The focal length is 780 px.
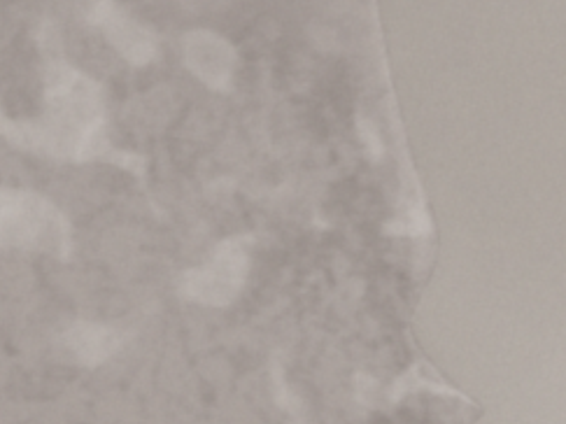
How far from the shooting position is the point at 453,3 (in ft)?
0.94

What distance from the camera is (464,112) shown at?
0.29 m

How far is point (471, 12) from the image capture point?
0.965 ft

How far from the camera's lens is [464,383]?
28.2 centimetres

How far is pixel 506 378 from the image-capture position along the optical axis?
0.975 ft

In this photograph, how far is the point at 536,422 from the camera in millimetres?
308

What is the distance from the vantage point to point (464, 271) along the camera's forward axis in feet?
0.94
